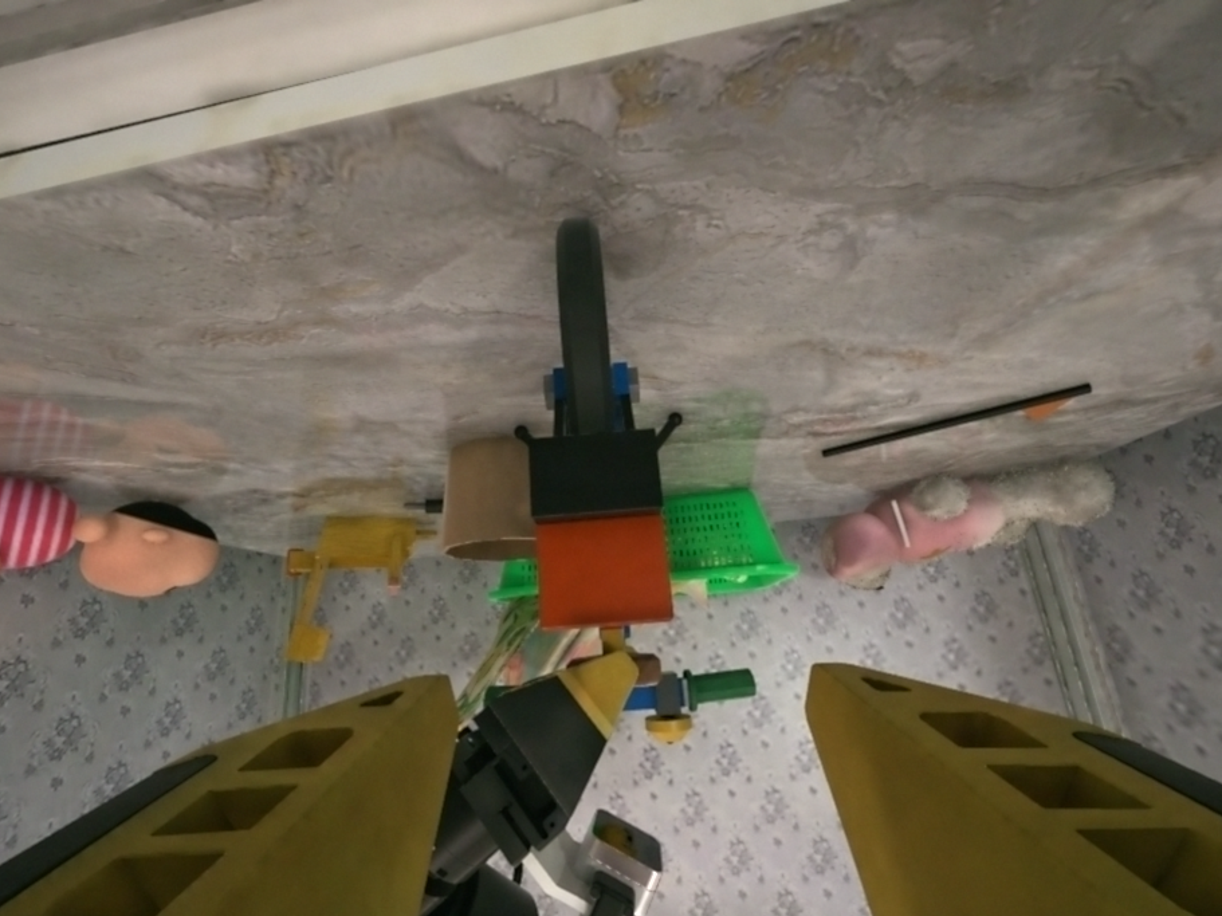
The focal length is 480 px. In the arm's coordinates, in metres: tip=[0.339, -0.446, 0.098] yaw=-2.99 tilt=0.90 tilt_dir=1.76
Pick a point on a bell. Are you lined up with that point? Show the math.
Bell: at (676, 723)
Where the gripper would land, going straight down: (572, 10)
Error right in the image ~ 0.037 m
Error up in the image ~ -0.280 m
Image right, in the arm's axes = (cos(yaw), sin(yaw)) = (cos(-2.99), sin(-2.99)) = (-0.989, -0.151)
Image up, in the arm's axes = (-sin(yaw), cos(yaw)) = (0.151, -0.989)
Move = error right * image right + error up * image up = 0.037 * (-0.989, -0.151) + (-0.280) * (0.151, -0.989) = (-0.079, 0.271) m
New position = tip + move = (0.339, -0.446) + (-0.079, 0.271) = (0.260, -0.175) m
Length of the move = sqrt((-0.079)**2 + 0.271**2) = 0.282 m
Lined up (within 0.02 m)? 0.282 >= 0.02, so no
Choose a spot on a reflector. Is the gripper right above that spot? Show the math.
Reflector: at (606, 592)
Where the gripper would land, going straight down: (572, 10)
Error right in the image ~ -0.003 m
Error up in the image ~ -0.021 m
Image right, in the arm's axes = (cos(yaw), sin(yaw)) = (cos(-2.99), sin(-2.99)) = (-0.989, -0.151)
Image up, in the arm's axes = (-sin(yaw), cos(yaw)) = (0.151, -0.989)
Move = error right * image right + error up * image up = -0.003 * (-0.989, -0.151) + (-0.021) * (0.151, -0.989) = (0.000, 0.021) m
New position = tip + move = (0.339, -0.446) + (0.000, 0.021) = (0.339, -0.425) m
Length of the move = sqrt(0.000**2 + 0.021**2) = 0.021 m
Lined up (within 0.02 m)? 0.021 >= 0.02, so no
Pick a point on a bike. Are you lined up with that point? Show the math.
Bike: at (581, 482)
Where the gripper would land, going straight down: (572, 10)
Error right in the image ~ -0.008 m
Error up in the image ~ -0.016 m
Image right, in the arm's axes = (cos(yaw), sin(yaw)) = (cos(-2.99), sin(-2.99)) = (-0.989, -0.151)
Image up, in the arm's axes = (-sin(yaw), cos(yaw)) = (0.151, -0.989)
Move = error right * image right + error up * image up = -0.008 * (-0.989, -0.151) + (-0.016) * (0.151, -0.989) = (0.005, 0.017) m
New position = tip + move = (0.339, -0.446) + (0.005, 0.017) = (0.344, -0.429) m
Length of the move = sqrt(0.005**2 + 0.017**2) = 0.018 m
Lined up (within 0.02 m)? 0.018 < 0.02, so yes
